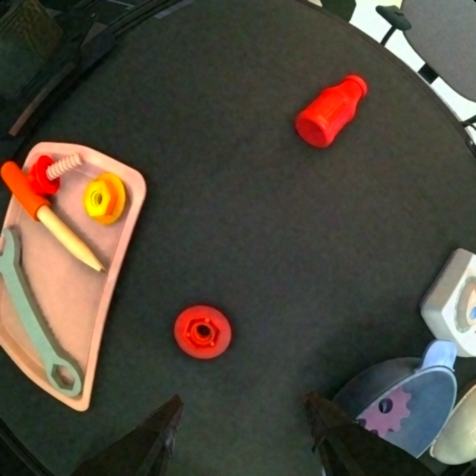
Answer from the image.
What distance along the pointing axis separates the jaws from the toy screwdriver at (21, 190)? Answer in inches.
2.7 inches
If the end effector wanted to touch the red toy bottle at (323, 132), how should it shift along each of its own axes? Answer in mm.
Right: 53 millimeters, up: 130 millimeters, forward: 84 millimeters
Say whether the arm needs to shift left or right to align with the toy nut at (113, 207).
Left
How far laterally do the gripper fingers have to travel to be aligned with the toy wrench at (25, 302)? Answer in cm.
Left: 18.5 centimeters
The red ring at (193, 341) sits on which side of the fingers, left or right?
Left
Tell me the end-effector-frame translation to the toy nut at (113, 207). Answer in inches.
Left: 3.5 inches, up: 3.2 inches, forward: 3.0 inches
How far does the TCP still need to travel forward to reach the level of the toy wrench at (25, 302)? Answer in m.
0.043 meters
